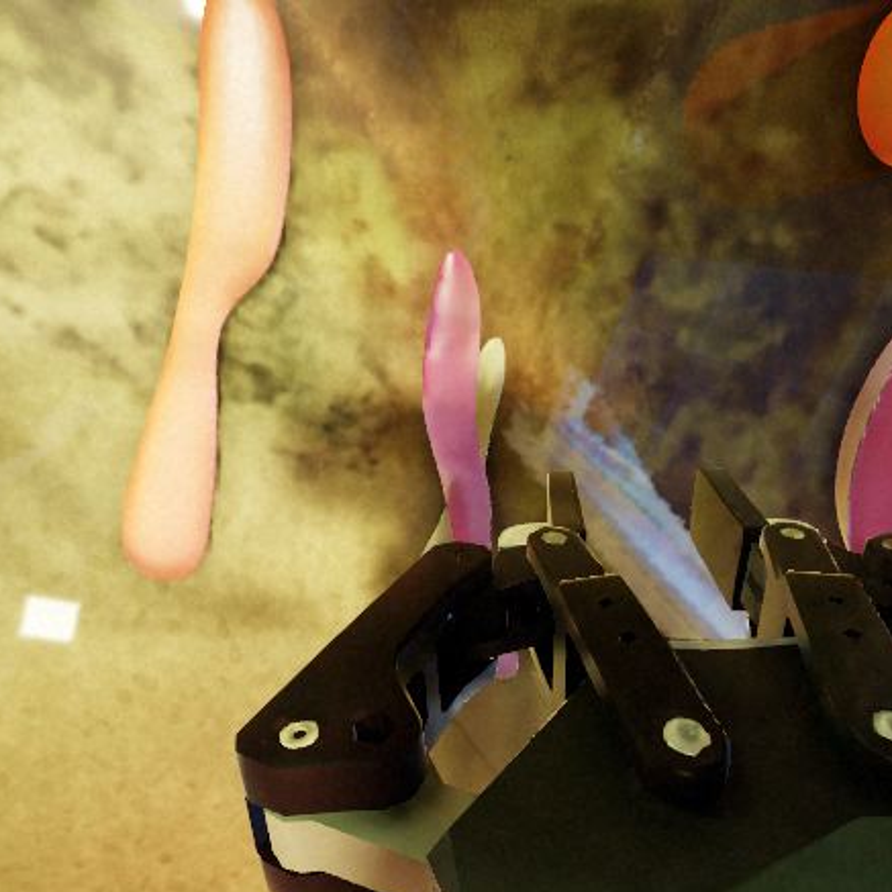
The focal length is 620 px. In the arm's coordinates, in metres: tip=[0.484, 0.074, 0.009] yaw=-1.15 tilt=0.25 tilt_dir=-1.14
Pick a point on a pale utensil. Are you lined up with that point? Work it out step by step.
Pale utensil: pixel (486, 413)
Where the gripper would land: (556, 433)
Offset right in the picture ≈ -0.028 m
Offset up in the picture ≈ 0.011 m
Picture right, in the arm's axes = (cos(yaw), sin(yaw)) = (cos(-1.15), sin(-1.15)) = (0.408, -0.913)
Picture up, in the arm's axes = (-sin(yaw), cos(yaw)) = (0.913, 0.408)
Move = offset right * picture right + offset up * picture up = -0.028 * (0.408, -0.913) + 0.011 * (0.913, 0.408) = (-0.001, 0.030) m
Goal = tip + move = (0.484, 0.074) + (-0.001, 0.030) = (0.483, 0.104) m
Length of the move = sqrt((-0.001)^2 + 0.030^2) = 0.030 m
Lined up (within 0.02 m)? 0.030 >= 0.02, so no
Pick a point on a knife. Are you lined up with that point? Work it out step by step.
Knife: pixel (456, 337)
Where the gripper would land: (556, 433)
Offset right in the picture ≈ -0.037 m
Offset up in the picture ≈ 0.038 m
Picture right, in the arm's axes = (cos(yaw), sin(yaw)) = (cos(-1.15), sin(-1.15)) = (0.408, -0.913)
Picture up, in the arm's axes = (-sin(yaw), cos(yaw)) = (0.913, 0.408)
Move = offset right * picture right + offset up * picture up = -0.037 * (0.408, -0.913) + 0.038 * (0.913, 0.408) = (0.020, 0.049) m
Goal = tip + move = (0.484, 0.074) + (0.020, 0.049) = (0.504, 0.123) m
Length of the move = sqrt(0.020^2 + 0.049^2) = 0.053 m
Lined up (within 0.02 m)? 0.053 >= 0.02, so no
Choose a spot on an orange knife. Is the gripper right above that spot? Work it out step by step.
Orange knife: pixel (252, 105)
Where the gripper would land: (556, 433)
Offset right in the picture ≈ -0.087 m
Offset up in the picture ≈ 0.101 m
Picture right, in the arm's axes = (cos(yaw), sin(yaw)) = (cos(-1.15), sin(-1.15)) = (0.408, -0.913)
Picture up, in the arm's axes = (-sin(yaw), cos(yaw)) = (0.913, 0.408)
Move = offset right * picture right + offset up * picture up = -0.087 * (0.408, -0.913) + 0.101 * (0.913, 0.408) = (0.057, 0.121) m
Goal = tip + move = (0.484, 0.074) + (0.057, 0.121) = (0.541, 0.195) m
Length of the move = sqrt(0.057^2 + 0.121^2) = 0.134 m
Lined up (within 0.02 m)? 0.134 >= 0.02, so no
